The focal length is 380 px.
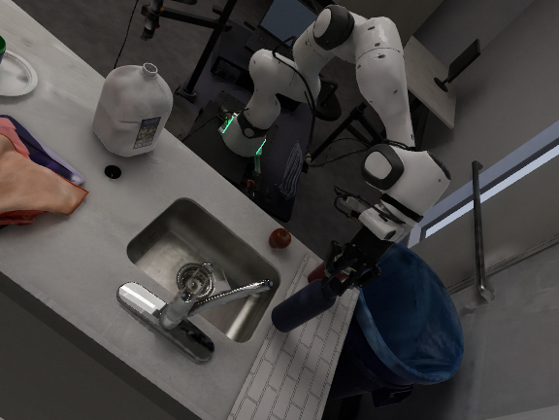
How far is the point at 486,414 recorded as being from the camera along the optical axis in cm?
125.0

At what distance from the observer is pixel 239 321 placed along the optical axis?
1117 millimetres

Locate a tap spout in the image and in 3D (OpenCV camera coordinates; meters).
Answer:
(227, 295), at (-0.115, 0.190, 0.844)

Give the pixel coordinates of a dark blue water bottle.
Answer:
(300, 302)

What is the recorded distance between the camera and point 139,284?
2.819 ft

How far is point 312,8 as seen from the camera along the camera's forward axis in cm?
222.4

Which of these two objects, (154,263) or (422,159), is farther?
(154,263)

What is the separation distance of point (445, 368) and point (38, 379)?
1.256 metres

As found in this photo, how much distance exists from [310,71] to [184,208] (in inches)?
21.94

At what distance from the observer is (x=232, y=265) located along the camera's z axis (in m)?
1.196

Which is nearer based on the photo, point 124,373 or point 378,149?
point 124,373

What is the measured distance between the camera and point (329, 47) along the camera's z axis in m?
0.919

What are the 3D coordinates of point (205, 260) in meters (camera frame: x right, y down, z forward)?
(-0.229, 0.155, 1.176)

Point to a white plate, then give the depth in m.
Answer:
[11,83], 0.981 m

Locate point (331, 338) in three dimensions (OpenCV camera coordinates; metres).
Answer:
(0.150, 0.368, 1.066)

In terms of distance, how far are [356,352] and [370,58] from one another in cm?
97.4

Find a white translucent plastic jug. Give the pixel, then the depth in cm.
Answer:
(130, 122), 94.0 cm

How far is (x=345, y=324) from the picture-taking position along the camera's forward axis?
1.125 m

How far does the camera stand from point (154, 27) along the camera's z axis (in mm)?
1001

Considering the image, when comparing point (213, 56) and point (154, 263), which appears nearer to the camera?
point (154, 263)

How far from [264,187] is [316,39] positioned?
2.160ft
